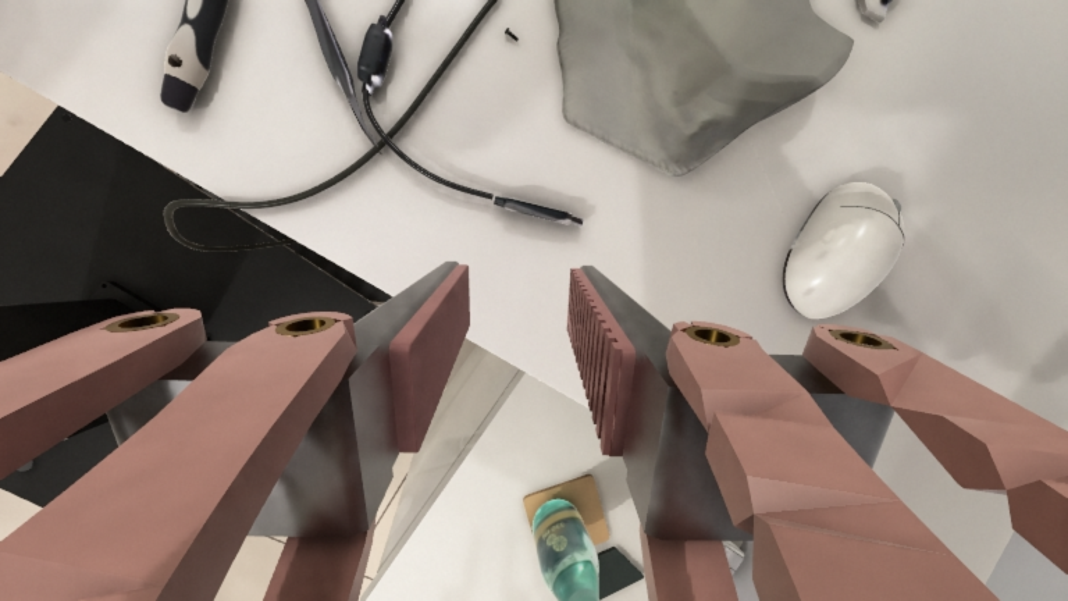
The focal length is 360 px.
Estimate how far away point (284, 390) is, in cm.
2.9
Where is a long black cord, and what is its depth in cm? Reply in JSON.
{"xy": [353, 167], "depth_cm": 21.0}
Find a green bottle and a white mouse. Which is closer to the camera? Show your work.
Green bottle: at (573, 580), depth ~ 36.1 cm
White mouse: at (829, 263), depth ~ 24.6 cm
Depths: 24.6 < 36.1
Answer: white mouse
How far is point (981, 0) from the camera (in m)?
0.28
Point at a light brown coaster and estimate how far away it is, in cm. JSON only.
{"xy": [581, 497], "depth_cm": 48.4}
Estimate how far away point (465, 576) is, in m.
0.47
